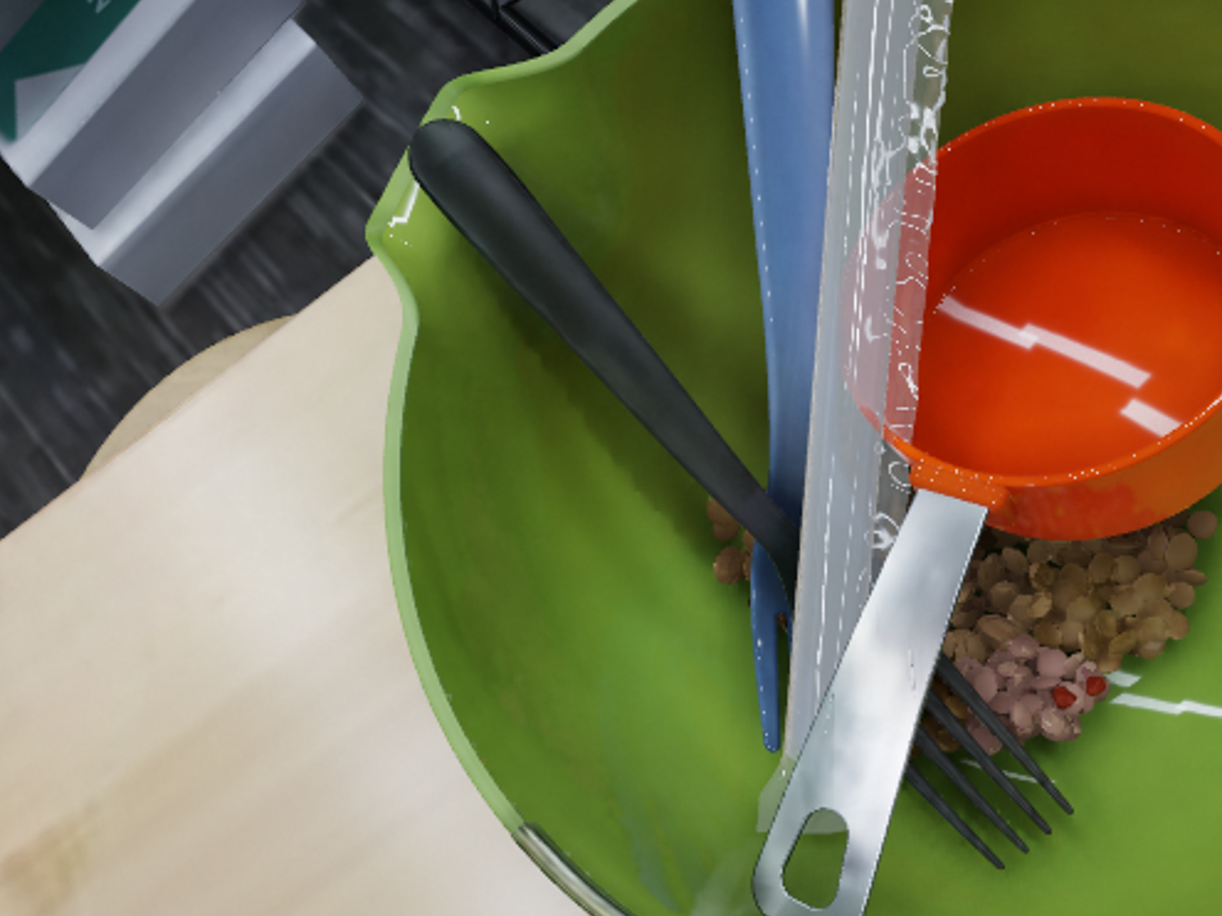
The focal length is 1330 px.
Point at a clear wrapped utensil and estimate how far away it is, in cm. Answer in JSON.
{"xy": [885, 156], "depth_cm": 21.2}
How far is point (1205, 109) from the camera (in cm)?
24.1
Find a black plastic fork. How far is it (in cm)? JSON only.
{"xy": [586, 329], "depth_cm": 23.7}
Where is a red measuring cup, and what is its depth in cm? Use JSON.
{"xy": [1057, 307], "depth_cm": 25.4}
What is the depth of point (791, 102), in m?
0.222
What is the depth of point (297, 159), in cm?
152.6
